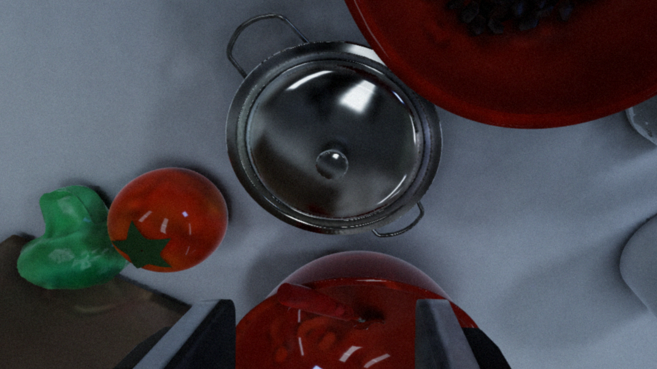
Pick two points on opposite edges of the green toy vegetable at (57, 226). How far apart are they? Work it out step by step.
Physical size: about 6.0 cm
Endpoints: (44, 193), (82, 288)
Apparent size = sqrt((82 - 44)^2 + (288 - 193)^2) = 102 px
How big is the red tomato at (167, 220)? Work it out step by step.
Physical size: about 5.9 cm
Endpoints: (151, 171), (184, 269)
Apparent size = sqrt((184 - 151)^2 + (269 - 171)^2) = 103 px
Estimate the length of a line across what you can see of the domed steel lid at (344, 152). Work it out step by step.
Physical size: about 9.9 cm
Endpoints: (252, 70), (409, 210)
Apparent size = sqrt((409 - 252)^2 + (210 - 70)^2) = 210 px
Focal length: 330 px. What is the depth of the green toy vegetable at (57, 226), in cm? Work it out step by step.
Depth = focal length * physical size / apparent size = 330 * 6.0 / 102 = 19.4 cm
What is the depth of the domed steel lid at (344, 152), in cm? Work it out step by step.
Depth = focal length * physical size / apparent size = 330 * 9.9 / 210 = 15.6 cm
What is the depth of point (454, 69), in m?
0.145
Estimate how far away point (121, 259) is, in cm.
19.9
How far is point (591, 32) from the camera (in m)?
0.150
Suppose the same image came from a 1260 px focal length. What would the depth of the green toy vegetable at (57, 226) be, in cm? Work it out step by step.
Depth = focal length * physical size / apparent size = 1260 * 6.0 / 102 = 74.1 cm
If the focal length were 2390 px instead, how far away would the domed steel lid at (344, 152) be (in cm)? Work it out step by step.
Depth = focal length * physical size / apparent size = 2390 * 9.9 / 210 = 112.7 cm
